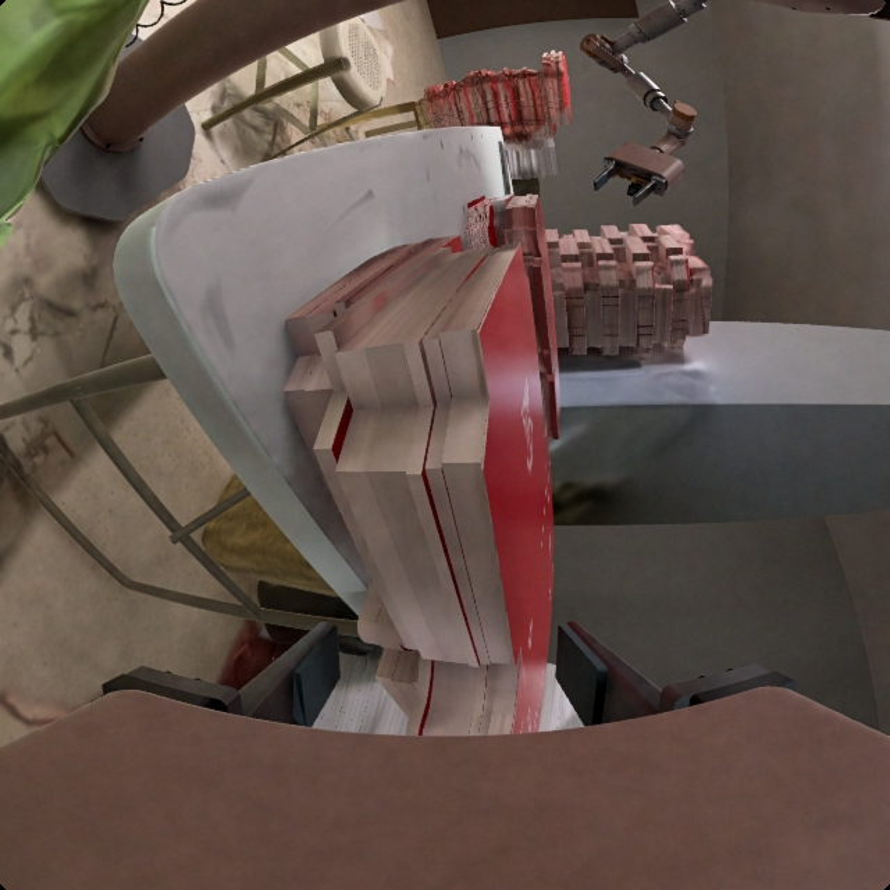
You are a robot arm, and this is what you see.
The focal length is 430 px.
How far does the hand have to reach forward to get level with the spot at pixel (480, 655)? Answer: Around 1.5cm forward.
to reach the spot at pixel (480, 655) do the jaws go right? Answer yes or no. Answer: Yes.
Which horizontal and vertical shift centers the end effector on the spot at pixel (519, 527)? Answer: About 2.6cm right and 4.5cm up.
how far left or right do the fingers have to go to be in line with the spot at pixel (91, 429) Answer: Estimate: 35.9cm left.
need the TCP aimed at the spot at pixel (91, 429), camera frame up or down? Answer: Up, as the camera sees it.
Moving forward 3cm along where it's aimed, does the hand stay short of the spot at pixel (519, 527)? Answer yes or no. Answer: No.
